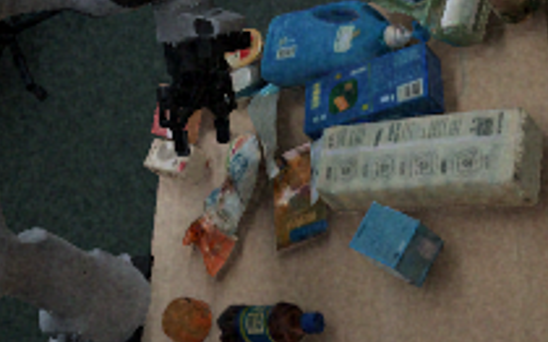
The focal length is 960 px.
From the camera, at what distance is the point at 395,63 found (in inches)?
56.62

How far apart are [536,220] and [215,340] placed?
50.9 centimetres

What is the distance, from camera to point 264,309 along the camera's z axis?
54.08 inches

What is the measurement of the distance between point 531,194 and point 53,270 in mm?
688

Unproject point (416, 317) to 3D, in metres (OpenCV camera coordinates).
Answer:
(0.184, 0.190, 1.302)

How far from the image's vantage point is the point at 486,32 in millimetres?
1436

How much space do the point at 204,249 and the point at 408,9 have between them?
0.49 meters

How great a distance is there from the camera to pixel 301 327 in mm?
1343

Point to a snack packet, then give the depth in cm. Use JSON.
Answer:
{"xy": [293, 223], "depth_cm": 146.6}

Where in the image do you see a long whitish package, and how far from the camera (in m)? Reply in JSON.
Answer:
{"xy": [486, 150], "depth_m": 1.263}

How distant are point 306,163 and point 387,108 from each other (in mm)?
166

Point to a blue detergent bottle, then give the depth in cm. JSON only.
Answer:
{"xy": [288, 50], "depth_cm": 155.1}

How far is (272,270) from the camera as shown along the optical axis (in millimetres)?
1472

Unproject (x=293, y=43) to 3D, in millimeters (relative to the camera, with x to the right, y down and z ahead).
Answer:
(31, -206, 1552)

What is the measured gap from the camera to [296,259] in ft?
4.77

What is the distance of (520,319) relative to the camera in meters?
1.22

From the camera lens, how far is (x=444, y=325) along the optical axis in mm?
1274
